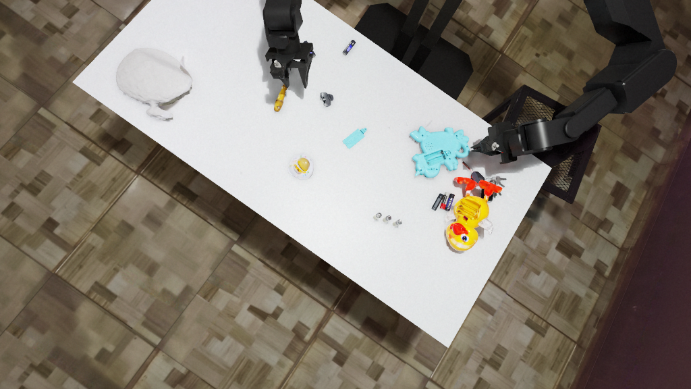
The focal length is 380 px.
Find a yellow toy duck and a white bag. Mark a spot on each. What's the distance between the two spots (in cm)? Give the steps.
Yellow toy duck: at (476, 217), depth ≈ 97.9 cm
White bag: at (158, 81), depth ≈ 97.8 cm
Gap across the image ≈ 88.4 cm
Depth gap = 97.9 − 97.8 = 0.1 cm
Straight-line distance = √(gap across the image² + depth gap²) = √(88.4² + 0.1²) = 88.4 cm
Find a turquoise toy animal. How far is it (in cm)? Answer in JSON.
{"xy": [436, 145], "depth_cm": 105.7}
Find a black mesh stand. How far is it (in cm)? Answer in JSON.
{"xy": [517, 103], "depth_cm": 146.6}
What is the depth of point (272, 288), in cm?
184.8
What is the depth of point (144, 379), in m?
1.717
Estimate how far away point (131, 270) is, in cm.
178.8
